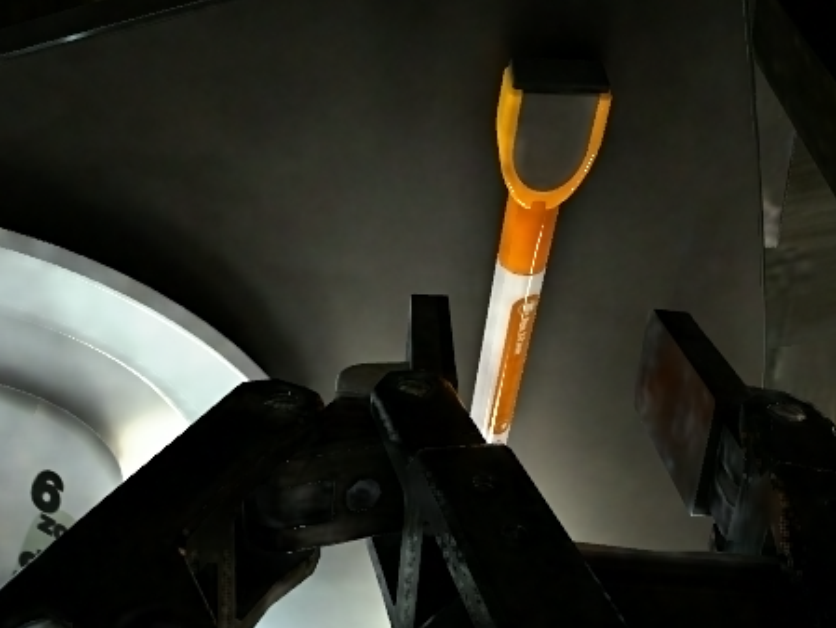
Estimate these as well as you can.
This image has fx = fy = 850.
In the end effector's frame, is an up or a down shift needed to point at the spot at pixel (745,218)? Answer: up
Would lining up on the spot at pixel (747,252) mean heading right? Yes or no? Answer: Yes.
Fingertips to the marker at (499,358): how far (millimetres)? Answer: 27
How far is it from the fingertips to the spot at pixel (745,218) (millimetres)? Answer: 52
